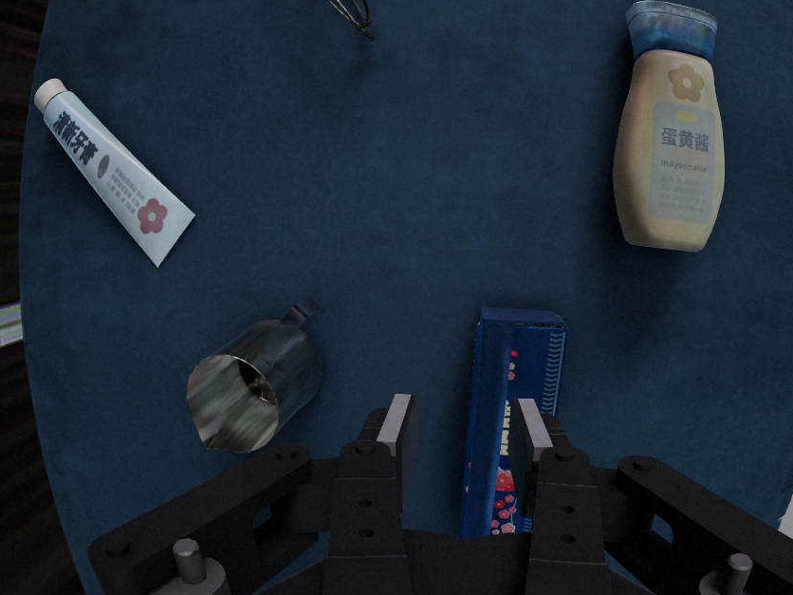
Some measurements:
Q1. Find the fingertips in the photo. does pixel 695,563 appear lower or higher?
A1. Lower.

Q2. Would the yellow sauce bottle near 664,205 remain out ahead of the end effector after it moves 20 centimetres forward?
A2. No.

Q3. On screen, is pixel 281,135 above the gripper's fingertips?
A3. Yes.

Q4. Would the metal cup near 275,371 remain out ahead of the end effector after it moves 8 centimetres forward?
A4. Yes.

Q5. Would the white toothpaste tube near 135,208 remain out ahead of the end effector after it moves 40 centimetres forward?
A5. No.

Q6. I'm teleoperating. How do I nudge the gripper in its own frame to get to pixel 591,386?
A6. Right by 8.8 centimetres, then down by 5.0 centimetres, then forward by 17.0 centimetres.

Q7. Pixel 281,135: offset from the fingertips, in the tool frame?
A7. Left by 12.1 centimetres, then up by 12.1 centimetres, then forward by 17.1 centimetres.

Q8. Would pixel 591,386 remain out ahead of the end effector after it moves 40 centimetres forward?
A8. No.

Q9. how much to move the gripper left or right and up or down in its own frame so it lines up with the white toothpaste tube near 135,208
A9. Left by 23.8 centimetres, then up by 7.7 centimetres.

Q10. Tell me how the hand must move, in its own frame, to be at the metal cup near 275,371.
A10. Left by 10.5 centimetres, then down by 1.9 centimetres, then forward by 10.7 centimetres.

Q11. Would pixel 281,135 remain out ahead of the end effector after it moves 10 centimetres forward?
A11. Yes.

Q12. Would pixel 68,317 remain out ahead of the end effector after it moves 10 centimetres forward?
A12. Yes.

